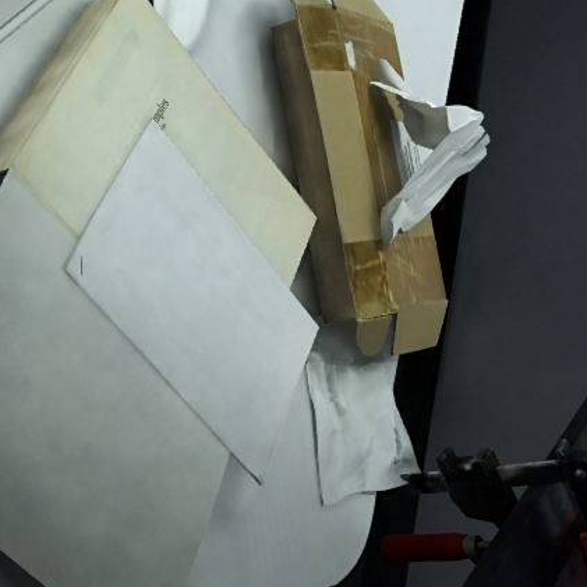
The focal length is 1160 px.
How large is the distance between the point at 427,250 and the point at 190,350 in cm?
31.1

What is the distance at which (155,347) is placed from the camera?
722 mm

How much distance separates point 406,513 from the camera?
2.177 m

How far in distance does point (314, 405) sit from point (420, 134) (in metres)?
0.243

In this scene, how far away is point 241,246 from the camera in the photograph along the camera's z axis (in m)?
0.811

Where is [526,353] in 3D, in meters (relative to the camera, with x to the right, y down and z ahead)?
(0.434, 0.110, 2.210)

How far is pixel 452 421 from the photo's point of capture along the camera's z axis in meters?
2.230

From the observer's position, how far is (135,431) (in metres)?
0.694

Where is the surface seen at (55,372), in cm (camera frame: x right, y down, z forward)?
(-13.4, 4.5, 64.7)

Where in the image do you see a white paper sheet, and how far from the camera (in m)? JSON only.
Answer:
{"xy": [195, 275], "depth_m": 0.767}

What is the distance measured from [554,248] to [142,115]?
1.666 m

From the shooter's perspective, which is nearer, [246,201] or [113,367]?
[113,367]

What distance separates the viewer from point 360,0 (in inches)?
38.73

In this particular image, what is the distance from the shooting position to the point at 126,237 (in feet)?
2.355

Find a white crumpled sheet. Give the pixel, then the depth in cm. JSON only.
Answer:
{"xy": [462, 142], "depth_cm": 90.2}

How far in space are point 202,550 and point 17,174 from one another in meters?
0.297

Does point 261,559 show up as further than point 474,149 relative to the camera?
No

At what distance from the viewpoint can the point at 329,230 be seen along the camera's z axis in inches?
36.82

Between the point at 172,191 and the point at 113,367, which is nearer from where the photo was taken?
the point at 113,367
